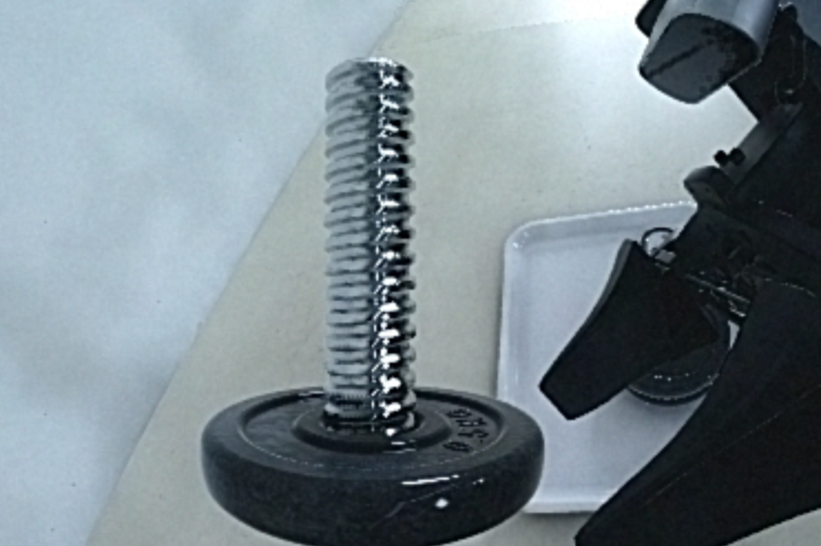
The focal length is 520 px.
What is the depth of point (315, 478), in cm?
9.5
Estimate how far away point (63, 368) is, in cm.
42.2
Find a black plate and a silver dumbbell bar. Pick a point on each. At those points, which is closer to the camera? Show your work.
Black plate: pixel (430, 491), depth: about 9.3 cm
Silver dumbbell bar: pixel (370, 321), depth: about 12.5 cm
Compare the depths: 9.3 < 12.5
Answer: black plate
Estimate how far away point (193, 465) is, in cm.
44.4
